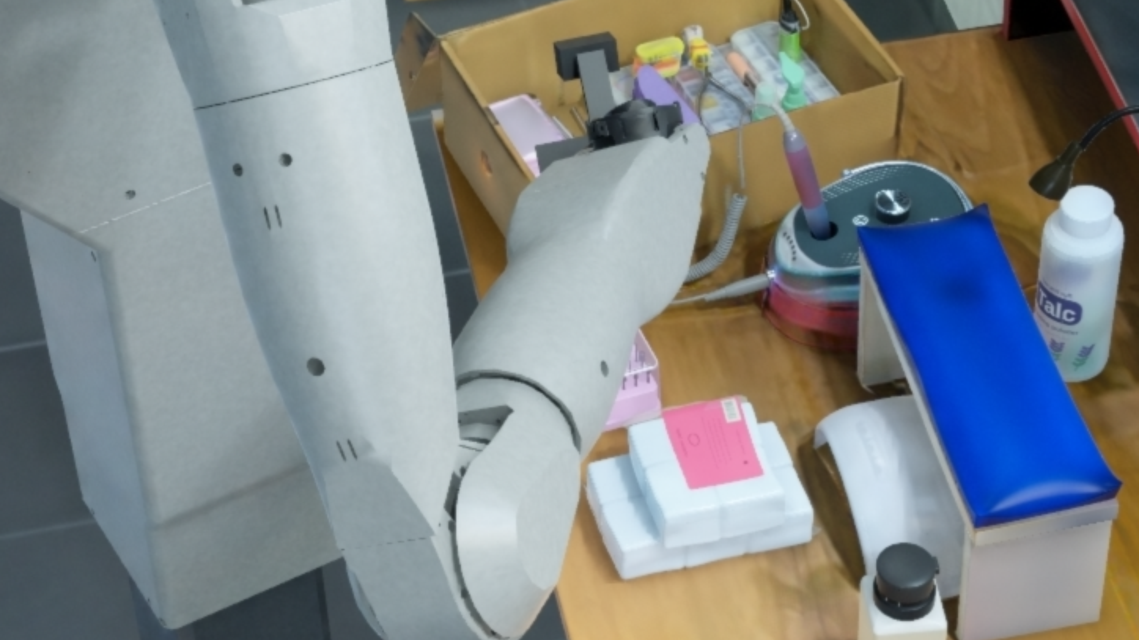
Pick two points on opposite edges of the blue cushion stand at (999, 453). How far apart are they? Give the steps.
Actual size ≈ 32.9 cm
Edges: (911, 223), (1066, 626)
Size in the image = sqrt((1066 - 911)^2 + (626 - 223)^2) = 432 px
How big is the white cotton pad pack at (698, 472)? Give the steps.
Actual size ≈ 9.8 cm
Edges: (641, 493), (764, 450)
Size in the image = sqrt((764 - 641)^2 + (493 - 450)^2) = 130 px
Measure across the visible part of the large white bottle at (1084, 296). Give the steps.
Actual size ≈ 6.0 cm
Edges: (1036, 292), (1115, 300)
Size in the image = sqrt((1115 - 1036)^2 + (300 - 292)^2) = 79 px
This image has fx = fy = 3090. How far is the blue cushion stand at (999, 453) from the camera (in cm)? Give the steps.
Distance = focal length * actual size / size in the image = 3090 * 32.9 / 432 = 235.3 cm
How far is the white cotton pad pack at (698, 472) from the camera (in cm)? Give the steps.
Distance = focal length * actual size / size in the image = 3090 * 9.8 / 130 = 232.9 cm
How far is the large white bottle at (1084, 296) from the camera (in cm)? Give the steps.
Distance = focal length * actual size / size in the image = 3090 * 6.0 / 79 = 234.7 cm
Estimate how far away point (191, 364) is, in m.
2.104
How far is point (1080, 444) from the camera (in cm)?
218.6
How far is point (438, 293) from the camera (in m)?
1.704
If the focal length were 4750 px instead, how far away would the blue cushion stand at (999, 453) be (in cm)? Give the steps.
Distance = focal length * actual size / size in the image = 4750 * 32.9 / 432 = 361.7 cm
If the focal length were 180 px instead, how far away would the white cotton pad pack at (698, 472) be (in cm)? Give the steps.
Distance = focal length * actual size / size in the image = 180 * 9.8 / 130 = 13.6 cm
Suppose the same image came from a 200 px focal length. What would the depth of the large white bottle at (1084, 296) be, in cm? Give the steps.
Distance = focal length * actual size / size in the image = 200 * 6.0 / 79 = 15.2 cm
